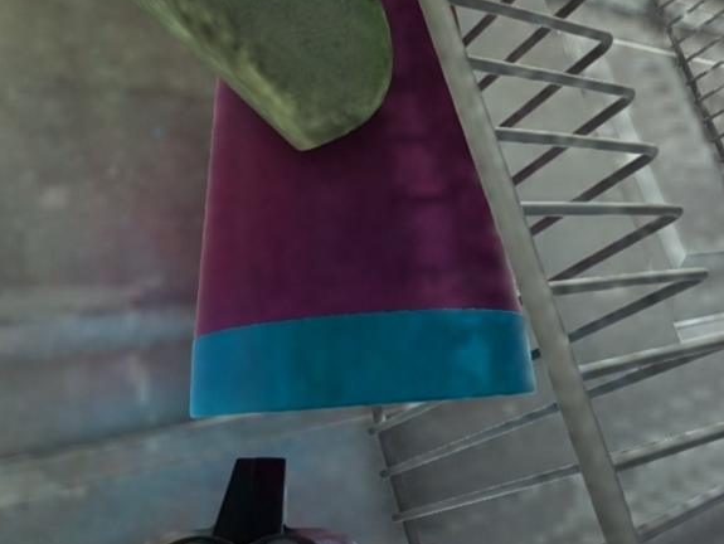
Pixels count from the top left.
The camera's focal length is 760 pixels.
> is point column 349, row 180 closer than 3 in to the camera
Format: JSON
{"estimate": false}
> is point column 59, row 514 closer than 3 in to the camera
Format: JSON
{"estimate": false}
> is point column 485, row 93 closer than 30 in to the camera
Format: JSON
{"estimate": true}
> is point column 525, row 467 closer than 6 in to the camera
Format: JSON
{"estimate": false}
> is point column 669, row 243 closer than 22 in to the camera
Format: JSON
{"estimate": true}
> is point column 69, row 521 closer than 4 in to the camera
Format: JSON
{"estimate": false}
